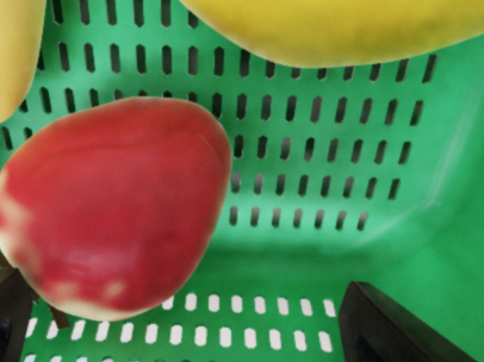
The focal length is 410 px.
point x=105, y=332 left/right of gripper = left
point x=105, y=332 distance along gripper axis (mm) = 43
